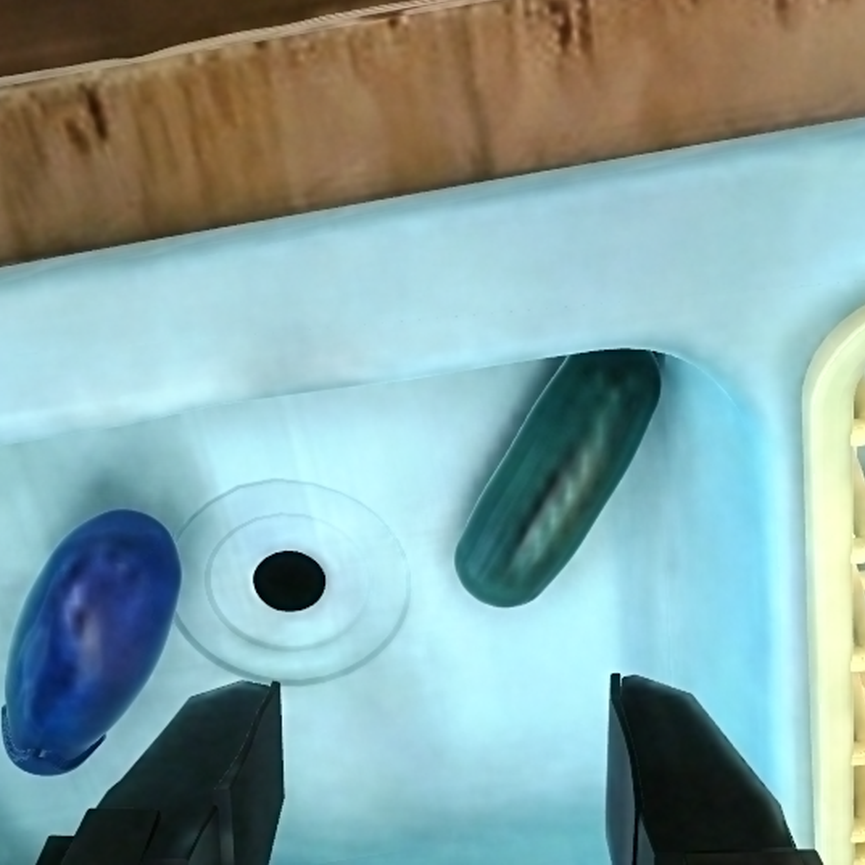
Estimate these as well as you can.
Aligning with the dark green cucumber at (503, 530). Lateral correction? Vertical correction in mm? right 12 / up 7
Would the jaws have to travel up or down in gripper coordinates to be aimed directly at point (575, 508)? up
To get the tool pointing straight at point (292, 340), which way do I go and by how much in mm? left 25 / up 59
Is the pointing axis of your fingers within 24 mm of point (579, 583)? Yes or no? No.
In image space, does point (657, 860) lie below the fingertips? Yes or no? Yes.
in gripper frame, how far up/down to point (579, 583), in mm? down 19
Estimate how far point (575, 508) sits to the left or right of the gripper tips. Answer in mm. right 28
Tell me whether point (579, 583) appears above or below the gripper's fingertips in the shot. Above.
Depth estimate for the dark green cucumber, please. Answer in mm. 257
